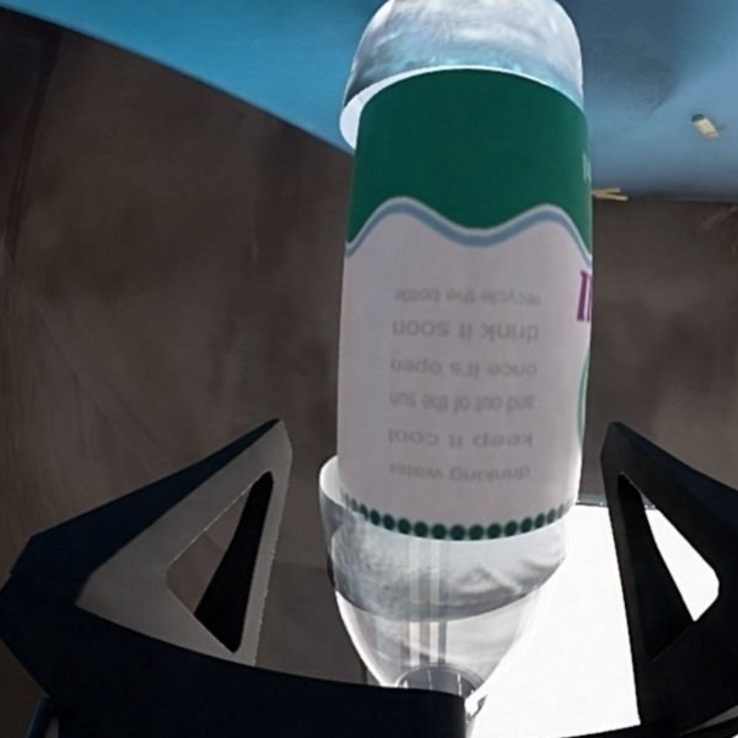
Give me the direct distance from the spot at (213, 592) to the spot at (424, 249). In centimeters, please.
Close to 9 centimeters.
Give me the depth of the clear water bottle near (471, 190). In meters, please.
It's about 0.07 meters away.
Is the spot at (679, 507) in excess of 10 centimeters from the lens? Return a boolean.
False
